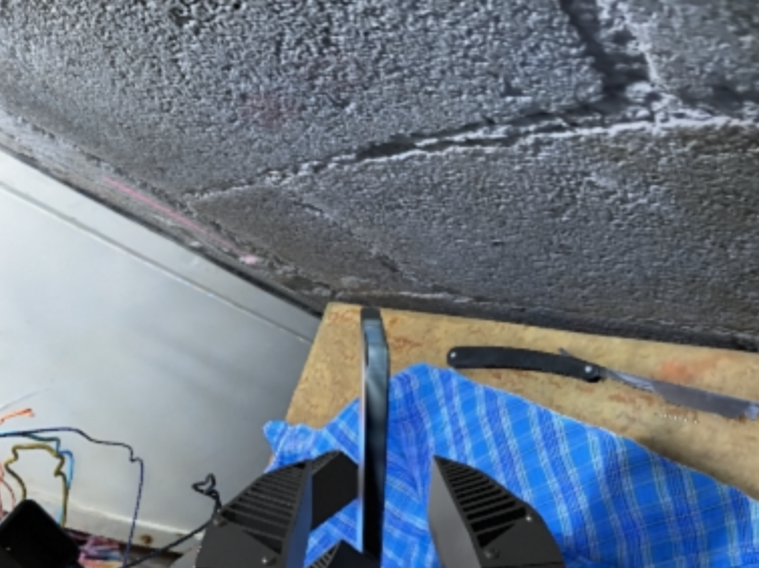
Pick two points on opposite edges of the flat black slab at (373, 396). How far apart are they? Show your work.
Physical size ≈ 10.5 cm
Opposite edges: (370, 557), (376, 306)
Size in pixels = sqrt((376 - 370)^2 + (557 - 306)^2) = 251 px
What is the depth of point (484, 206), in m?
0.27
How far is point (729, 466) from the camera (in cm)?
26.2
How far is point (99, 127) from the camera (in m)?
0.35
